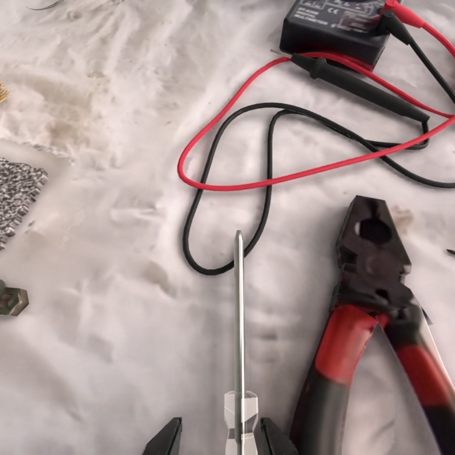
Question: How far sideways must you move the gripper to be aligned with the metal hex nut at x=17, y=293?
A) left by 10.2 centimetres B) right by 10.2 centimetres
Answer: A)

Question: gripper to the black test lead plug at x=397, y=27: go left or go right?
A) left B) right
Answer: B)

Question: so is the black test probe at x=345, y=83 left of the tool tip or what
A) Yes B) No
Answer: B)

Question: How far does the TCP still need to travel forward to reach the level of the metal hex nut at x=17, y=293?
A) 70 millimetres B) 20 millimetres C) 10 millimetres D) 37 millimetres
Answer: D)

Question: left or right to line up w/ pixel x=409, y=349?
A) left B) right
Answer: B)

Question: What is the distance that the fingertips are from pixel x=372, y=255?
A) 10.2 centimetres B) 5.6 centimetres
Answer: A)

